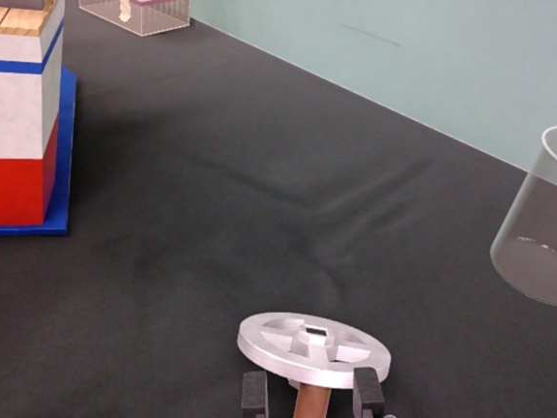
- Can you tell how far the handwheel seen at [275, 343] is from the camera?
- 22.7 centimetres.
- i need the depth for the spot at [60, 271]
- 27.3 centimetres.
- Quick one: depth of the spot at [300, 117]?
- 46.6 centimetres.
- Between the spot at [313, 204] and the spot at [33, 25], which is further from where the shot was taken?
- The spot at [313, 204].
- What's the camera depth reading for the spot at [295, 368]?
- 19.6 centimetres.
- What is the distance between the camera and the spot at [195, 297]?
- 27.3 centimetres.
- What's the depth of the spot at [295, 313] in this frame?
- 27.4 centimetres.
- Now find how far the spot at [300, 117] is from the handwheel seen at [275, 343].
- 28.3 centimetres.
